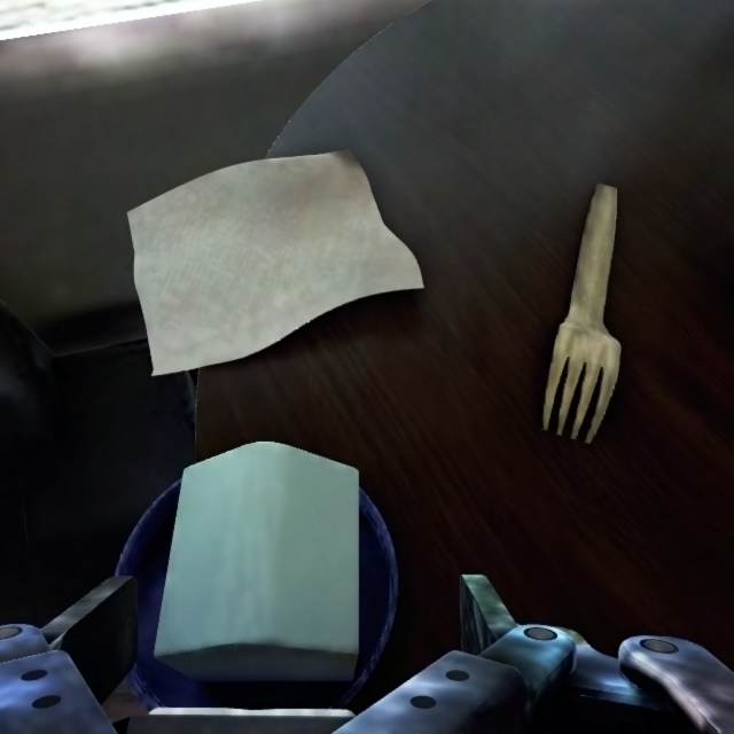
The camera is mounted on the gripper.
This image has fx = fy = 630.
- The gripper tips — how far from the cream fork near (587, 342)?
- 16.4 centimeters
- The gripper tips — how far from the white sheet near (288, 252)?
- 17.7 centimeters
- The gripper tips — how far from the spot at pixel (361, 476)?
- 8.3 centimeters
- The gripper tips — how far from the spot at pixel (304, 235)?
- 18.5 centimeters
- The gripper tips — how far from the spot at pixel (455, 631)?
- 7.5 centimeters
